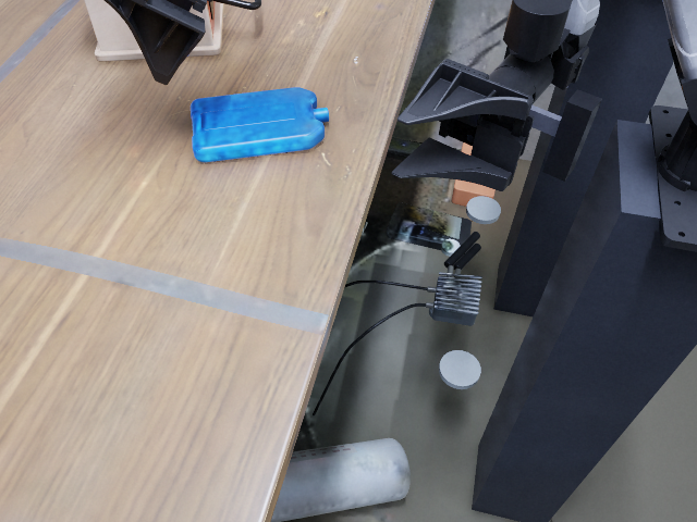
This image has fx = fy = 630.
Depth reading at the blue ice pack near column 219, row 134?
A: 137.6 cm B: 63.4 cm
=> B
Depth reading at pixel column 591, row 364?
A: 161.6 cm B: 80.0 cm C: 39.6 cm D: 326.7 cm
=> B
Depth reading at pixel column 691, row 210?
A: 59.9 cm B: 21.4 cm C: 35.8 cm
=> A
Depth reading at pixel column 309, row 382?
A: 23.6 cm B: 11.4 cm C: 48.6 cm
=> C
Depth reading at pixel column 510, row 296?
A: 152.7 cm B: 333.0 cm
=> A
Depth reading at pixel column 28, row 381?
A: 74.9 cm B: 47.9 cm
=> B
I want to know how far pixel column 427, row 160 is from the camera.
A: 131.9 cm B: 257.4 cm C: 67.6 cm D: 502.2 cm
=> C
